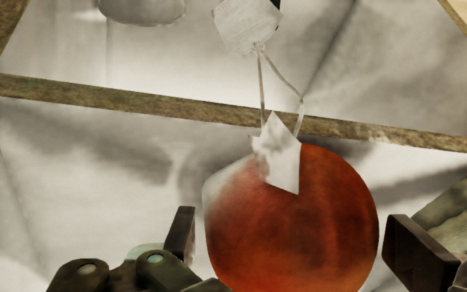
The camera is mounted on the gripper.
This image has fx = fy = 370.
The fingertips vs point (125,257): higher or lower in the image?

higher

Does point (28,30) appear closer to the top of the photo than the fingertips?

yes

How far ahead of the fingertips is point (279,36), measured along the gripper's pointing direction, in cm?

34.5 centimeters

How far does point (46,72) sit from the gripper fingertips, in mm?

161 millimeters

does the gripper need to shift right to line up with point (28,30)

no

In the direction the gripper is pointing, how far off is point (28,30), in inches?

1.4 inches

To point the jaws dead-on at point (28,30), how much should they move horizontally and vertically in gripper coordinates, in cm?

left: 12.3 centimeters, up: 8.3 centimeters

